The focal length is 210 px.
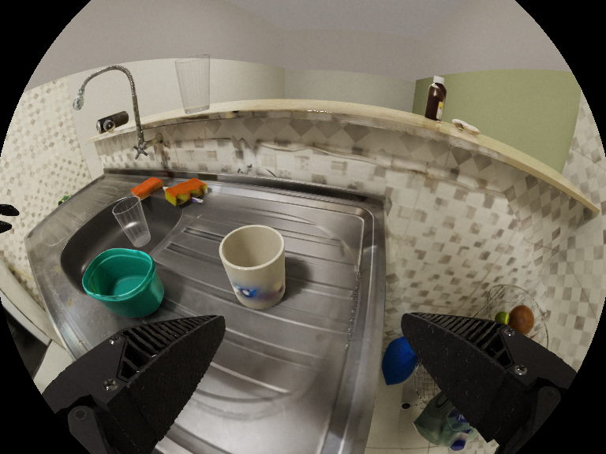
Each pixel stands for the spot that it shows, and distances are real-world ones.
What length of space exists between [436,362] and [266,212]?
0.421 m

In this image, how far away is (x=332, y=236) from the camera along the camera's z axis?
392 millimetres

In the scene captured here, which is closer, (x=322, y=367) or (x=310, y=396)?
(x=310, y=396)

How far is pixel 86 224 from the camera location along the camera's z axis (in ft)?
1.348

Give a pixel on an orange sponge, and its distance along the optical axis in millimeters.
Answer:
(187,189), 472 millimeters

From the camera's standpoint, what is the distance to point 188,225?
1.341 feet

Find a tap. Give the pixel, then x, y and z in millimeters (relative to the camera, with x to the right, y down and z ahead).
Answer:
(134, 97), at (-457, -352, 377)

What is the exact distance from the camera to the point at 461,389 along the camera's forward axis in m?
0.045

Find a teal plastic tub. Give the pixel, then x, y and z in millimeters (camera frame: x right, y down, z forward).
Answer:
(136, 296), at (-212, 88, 204)

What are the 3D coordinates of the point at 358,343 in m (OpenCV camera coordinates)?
(0.065, 0.136, 0.220)

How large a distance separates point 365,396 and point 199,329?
0.638ft

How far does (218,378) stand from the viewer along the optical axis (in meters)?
0.186

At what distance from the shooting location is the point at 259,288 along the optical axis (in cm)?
23.6

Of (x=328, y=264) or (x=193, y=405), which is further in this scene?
(x=328, y=264)

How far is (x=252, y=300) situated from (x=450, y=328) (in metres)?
0.228

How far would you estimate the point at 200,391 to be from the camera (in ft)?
0.555

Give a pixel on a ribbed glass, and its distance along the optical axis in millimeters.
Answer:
(136, 234), 465 millimeters

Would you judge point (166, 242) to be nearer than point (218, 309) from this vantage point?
No

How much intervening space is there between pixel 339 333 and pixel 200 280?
0.712 feet

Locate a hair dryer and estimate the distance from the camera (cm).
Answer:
(102,125), 51.3 cm

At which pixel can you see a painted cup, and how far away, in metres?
(263, 248), 0.292 metres

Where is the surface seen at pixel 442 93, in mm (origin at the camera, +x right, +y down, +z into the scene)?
(335, -321, 367)

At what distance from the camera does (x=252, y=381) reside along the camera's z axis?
0.617 ft
